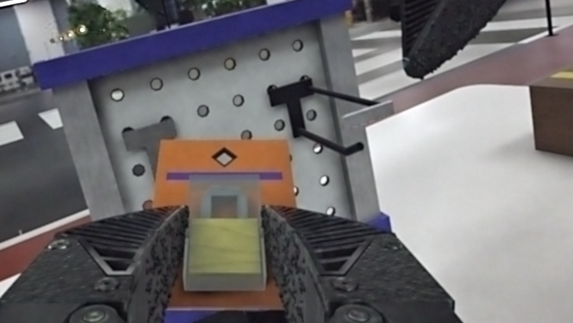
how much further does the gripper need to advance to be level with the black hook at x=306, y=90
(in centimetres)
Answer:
About 16.5 centimetres.
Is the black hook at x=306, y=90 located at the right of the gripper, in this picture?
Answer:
Yes.
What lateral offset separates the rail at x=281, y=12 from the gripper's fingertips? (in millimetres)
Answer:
Right 37 millimetres.
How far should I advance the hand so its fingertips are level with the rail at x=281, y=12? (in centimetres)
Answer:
About 14.8 centimetres.
